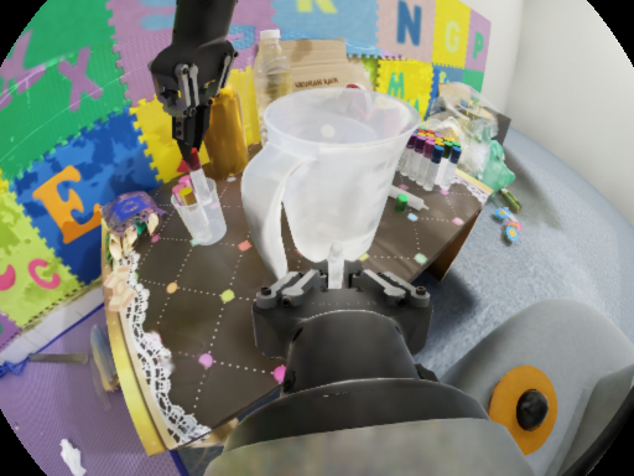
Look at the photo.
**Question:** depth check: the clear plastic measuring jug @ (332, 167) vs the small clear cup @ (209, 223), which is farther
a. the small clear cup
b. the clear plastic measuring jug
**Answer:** a

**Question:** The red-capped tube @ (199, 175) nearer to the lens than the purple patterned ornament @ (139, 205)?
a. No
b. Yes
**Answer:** b

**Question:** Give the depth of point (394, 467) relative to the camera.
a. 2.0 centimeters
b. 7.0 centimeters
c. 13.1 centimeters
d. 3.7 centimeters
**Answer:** a

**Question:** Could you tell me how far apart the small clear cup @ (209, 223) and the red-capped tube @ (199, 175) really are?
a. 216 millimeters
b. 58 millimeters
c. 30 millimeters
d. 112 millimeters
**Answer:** b

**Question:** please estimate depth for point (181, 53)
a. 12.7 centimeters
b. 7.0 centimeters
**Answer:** a

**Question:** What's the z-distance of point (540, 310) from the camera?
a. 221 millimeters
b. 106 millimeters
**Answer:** a

